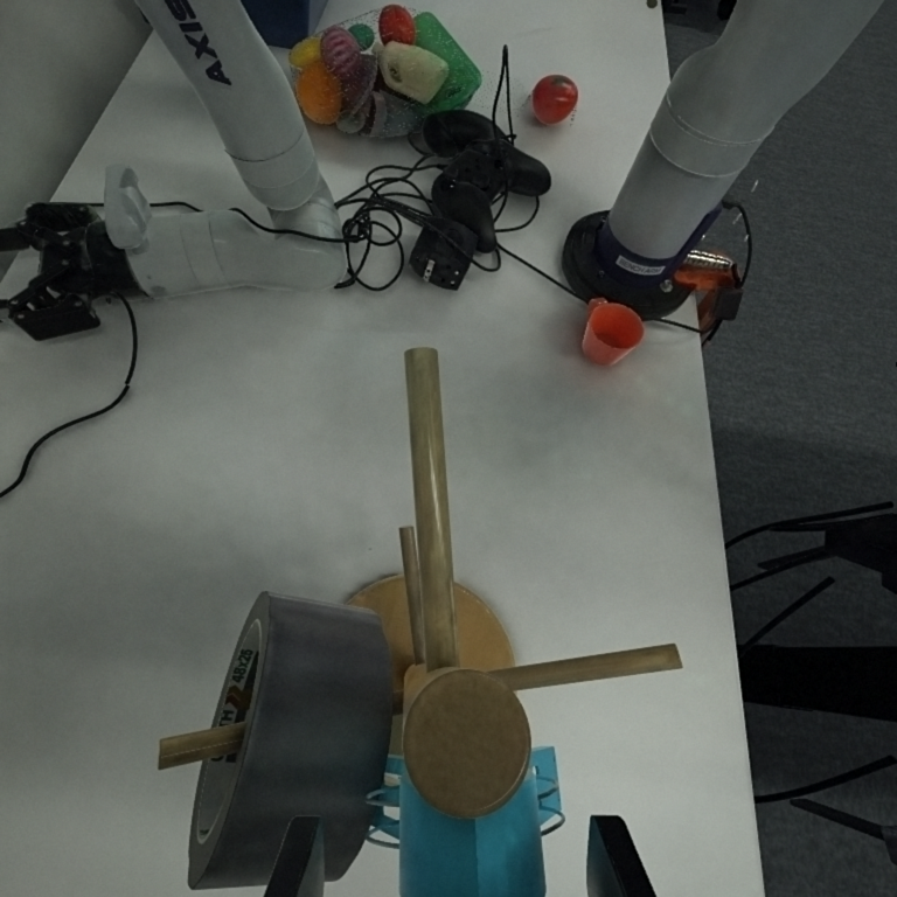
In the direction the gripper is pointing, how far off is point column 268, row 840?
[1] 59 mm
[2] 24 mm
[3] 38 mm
3
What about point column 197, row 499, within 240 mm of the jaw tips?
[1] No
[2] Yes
1
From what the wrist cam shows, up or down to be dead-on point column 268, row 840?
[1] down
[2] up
1
